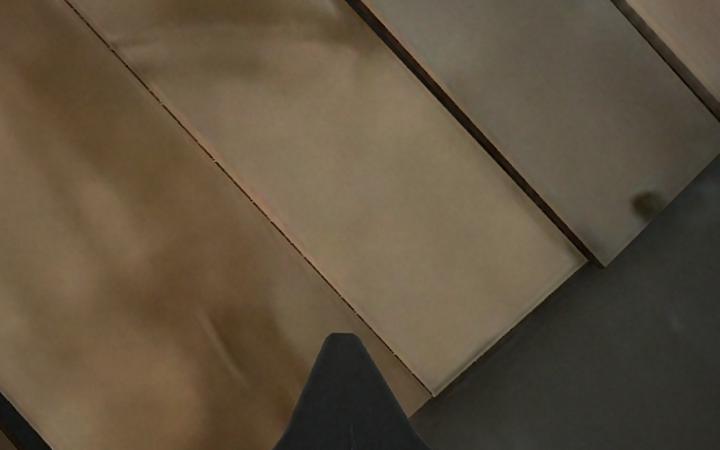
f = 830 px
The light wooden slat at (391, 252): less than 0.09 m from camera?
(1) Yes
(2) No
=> (2)
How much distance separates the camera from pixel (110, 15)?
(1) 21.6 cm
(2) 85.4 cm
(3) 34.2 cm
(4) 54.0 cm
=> (1)
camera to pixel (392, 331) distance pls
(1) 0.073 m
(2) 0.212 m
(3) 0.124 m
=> (2)
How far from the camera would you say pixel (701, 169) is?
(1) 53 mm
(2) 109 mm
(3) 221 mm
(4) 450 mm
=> (3)
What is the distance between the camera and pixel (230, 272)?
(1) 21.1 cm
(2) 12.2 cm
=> (1)
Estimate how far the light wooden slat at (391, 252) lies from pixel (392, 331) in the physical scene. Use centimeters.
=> 2.0 cm
